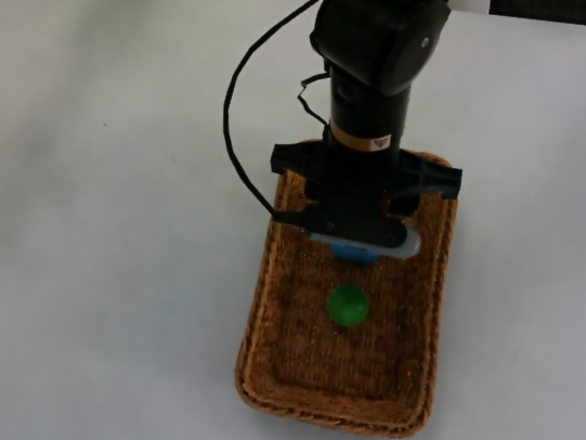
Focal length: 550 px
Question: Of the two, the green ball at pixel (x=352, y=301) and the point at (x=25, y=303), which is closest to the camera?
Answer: The green ball at pixel (x=352, y=301)

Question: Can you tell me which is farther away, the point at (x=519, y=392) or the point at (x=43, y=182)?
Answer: The point at (x=43, y=182)

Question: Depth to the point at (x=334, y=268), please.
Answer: 0.622 metres

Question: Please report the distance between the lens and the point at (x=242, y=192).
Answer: 0.684 metres

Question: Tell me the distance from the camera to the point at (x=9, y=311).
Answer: 0.666 metres

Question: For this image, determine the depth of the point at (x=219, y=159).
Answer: 0.702 metres

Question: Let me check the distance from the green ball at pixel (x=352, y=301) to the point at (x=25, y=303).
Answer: 0.403 metres

